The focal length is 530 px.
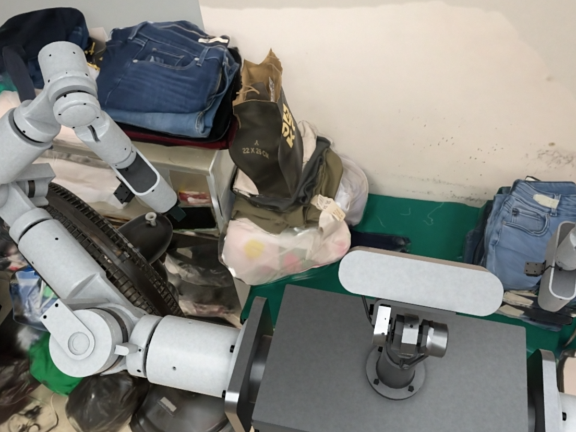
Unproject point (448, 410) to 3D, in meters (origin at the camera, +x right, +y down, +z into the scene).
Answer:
(0.181, 0.219, 0.590)

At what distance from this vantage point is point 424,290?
1.640ft

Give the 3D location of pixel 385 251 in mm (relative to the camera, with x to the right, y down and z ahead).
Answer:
(98, 36, 529)

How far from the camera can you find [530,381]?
0.67 meters

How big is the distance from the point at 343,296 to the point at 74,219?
0.54 m

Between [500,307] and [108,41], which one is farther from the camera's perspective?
[500,307]

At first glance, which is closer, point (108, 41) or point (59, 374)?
point (108, 41)

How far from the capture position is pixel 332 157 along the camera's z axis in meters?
1.42

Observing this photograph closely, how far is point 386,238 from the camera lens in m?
1.45

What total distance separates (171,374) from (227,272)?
959 mm

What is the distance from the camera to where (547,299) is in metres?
1.00

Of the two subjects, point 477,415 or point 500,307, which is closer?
point 477,415

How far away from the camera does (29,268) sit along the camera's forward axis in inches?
71.70

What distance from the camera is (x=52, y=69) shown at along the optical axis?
2.305 ft

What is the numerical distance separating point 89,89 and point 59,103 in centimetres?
4.4

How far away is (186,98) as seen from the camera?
1.11 meters

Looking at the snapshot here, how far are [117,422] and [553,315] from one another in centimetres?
143.1

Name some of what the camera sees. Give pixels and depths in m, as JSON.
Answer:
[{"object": "dark grey paper bag", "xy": [272, 136], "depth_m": 1.197}, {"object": "folded olive garment", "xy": [280, 223], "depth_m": 1.291}, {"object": "jeans", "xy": [144, 65], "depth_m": 1.147}]
